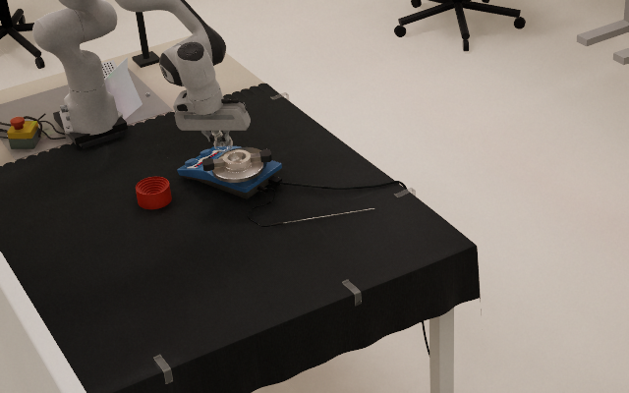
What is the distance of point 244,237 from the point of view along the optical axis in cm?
296.3

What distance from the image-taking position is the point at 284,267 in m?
2.836

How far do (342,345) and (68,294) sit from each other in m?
0.698

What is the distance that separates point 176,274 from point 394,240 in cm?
56.9

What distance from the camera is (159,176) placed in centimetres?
325.7

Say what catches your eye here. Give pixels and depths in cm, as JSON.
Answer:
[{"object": "red round flask stand", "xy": [155, 192], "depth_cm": 315.0}, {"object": "emergency stop box", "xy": [26, 135], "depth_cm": 341.0}, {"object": "silver metal heating block", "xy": [245, 171], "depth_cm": 306.7}]

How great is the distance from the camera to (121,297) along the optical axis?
2.777 meters

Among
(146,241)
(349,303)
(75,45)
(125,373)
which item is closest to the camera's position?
(125,373)

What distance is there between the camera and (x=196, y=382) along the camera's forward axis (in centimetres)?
258.7

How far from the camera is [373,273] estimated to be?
2.790 metres

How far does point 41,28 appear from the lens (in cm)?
321.3

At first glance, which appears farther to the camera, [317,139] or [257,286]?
[317,139]

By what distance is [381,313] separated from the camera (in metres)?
2.792

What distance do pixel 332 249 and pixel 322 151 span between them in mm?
501

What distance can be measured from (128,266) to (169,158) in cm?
54.4

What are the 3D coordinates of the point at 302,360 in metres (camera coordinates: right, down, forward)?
(-0.030, 0.398, 2.723)

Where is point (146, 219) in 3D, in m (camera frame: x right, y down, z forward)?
(-0.459, 0.063, 3.067)

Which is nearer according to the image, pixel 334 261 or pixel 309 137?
pixel 334 261
